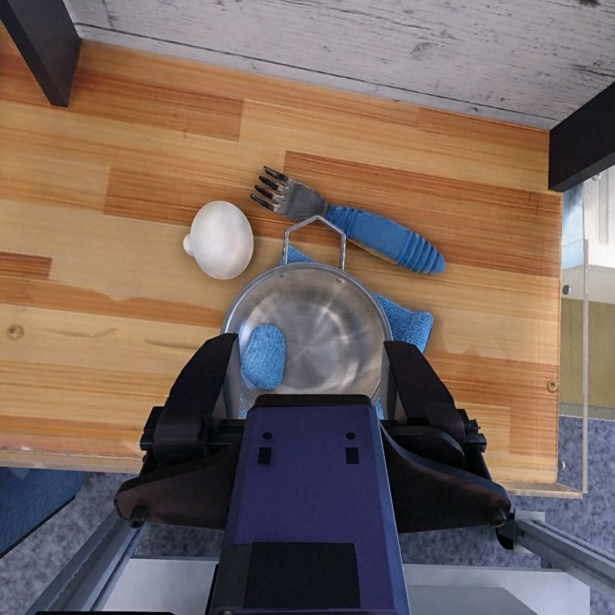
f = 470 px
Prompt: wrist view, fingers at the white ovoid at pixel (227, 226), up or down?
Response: up

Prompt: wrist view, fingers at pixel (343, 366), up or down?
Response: down

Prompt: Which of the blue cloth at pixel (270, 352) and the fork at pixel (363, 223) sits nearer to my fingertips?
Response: blue cloth

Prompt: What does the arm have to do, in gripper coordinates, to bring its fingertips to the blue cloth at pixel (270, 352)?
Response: 2.3 cm left, 5.5 cm down, 8.7 cm forward

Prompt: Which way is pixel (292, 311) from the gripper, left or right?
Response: left

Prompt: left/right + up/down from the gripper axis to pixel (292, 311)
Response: 1.1 cm left, 3.8 cm down

